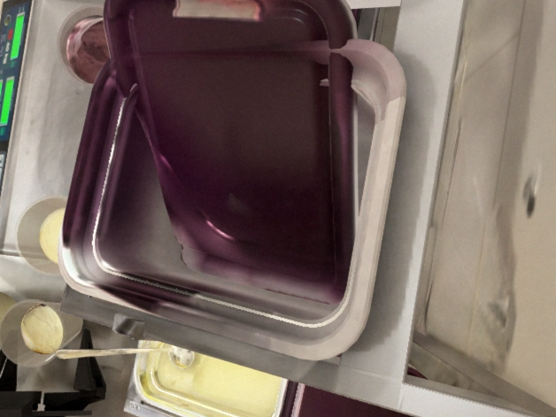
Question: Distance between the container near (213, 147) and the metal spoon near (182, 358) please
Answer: It's about 13.0in.

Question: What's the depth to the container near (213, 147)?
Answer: Roughly 11.8in from the viewpoint.

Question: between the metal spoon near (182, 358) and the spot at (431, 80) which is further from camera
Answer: I'd go with the metal spoon near (182, 358).

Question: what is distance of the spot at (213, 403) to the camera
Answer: 21.4in, roughly.

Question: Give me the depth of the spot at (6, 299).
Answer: The depth is 29.8in.

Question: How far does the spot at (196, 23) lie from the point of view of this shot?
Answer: I'd say 10.5in.

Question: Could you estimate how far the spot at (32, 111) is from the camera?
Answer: That's 26.9in.

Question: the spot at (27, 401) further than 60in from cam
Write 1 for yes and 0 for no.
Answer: 0

